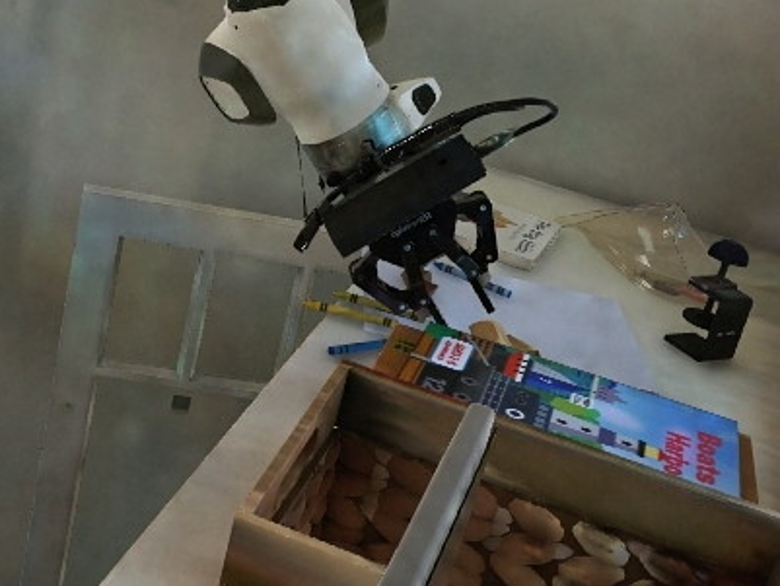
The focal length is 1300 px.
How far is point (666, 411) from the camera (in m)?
1.010
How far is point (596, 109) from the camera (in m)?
1.713
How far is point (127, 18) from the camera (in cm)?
189.1
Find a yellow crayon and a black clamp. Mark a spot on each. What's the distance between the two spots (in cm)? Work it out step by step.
Yellow crayon: at (351, 314), depth ~ 119.7 cm
Black clamp: at (734, 308), depth ~ 127.0 cm
Difference in the image plane ~ 38.0 cm
Depth difference = 127.0 - 119.7 = 7.3 cm
Total distance = sqrt(difference in the image plane**2 + depth difference**2) = sqrt(38.0**2 + 7.3**2) = 38.7 cm
